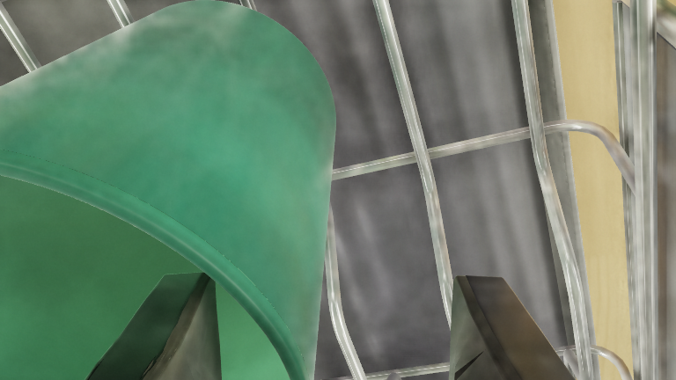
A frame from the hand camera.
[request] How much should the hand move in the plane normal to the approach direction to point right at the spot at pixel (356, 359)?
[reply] You'd move 6 mm right and 44 mm down.
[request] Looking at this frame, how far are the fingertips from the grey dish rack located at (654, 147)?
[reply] Something like 72 mm.
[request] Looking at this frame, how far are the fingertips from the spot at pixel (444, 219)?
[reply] Something like 109 mm.
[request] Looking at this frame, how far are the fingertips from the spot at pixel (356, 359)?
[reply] Something like 77 mm.
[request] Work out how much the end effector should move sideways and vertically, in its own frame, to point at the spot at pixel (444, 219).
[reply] The gripper should go 36 mm right and 15 mm down.
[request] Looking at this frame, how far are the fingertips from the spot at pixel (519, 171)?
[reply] Something like 110 mm.
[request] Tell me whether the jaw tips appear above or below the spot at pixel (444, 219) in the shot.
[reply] In the shot, the jaw tips are below the spot at pixel (444, 219).
